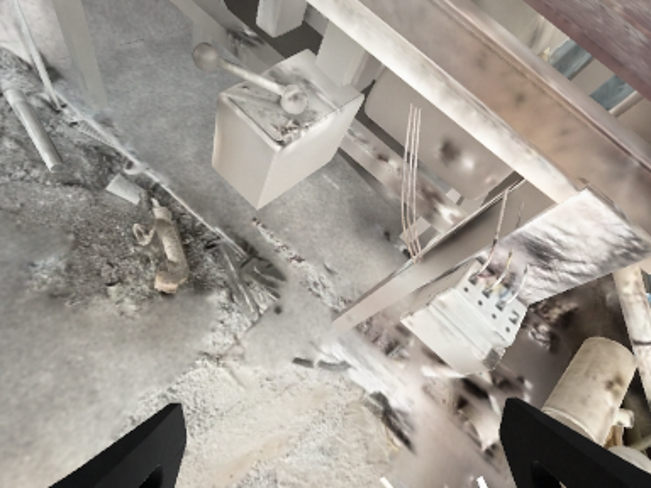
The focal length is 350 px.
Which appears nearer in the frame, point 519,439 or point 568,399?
point 519,439

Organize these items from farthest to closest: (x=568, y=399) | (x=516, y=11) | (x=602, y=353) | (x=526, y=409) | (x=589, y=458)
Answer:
(x=602, y=353) > (x=568, y=399) > (x=516, y=11) > (x=526, y=409) > (x=589, y=458)

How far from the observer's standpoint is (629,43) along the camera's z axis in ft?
0.807

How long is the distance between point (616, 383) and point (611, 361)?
0.049 meters

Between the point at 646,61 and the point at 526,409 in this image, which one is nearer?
the point at 526,409

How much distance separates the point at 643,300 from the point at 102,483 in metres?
1.033

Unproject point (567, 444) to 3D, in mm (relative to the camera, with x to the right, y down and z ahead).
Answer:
(49, 41, 72)

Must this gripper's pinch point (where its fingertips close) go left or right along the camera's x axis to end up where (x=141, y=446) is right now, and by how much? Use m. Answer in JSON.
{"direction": "left", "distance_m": 0.044}

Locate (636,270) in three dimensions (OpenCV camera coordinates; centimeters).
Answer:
(67.7, 5.8, 77.4)

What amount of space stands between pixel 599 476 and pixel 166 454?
0.307 feet

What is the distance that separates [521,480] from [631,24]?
13.28 inches

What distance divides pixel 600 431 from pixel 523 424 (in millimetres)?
886

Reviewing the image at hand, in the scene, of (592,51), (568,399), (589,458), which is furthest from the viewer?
(568,399)

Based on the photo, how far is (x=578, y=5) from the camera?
0.806 feet

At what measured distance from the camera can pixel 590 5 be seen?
10.00 inches

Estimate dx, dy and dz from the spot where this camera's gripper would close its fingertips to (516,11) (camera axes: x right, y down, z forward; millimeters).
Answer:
(333, -463, 531)

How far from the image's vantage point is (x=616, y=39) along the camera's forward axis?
9.45 inches

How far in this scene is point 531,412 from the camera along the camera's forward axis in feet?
0.281

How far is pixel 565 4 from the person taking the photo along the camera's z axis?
238 mm

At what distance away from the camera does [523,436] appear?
8.8 centimetres

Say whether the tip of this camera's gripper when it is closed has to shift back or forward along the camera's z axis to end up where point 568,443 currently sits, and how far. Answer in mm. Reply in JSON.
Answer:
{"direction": "back", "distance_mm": 27}

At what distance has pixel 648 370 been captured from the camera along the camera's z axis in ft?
2.652

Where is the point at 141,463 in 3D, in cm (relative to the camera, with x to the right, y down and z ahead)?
(-4.0, 4.8, 7.7)

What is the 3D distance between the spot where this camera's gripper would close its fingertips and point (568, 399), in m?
0.896

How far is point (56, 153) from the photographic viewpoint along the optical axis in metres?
0.782

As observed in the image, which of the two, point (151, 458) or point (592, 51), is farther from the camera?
point (592, 51)
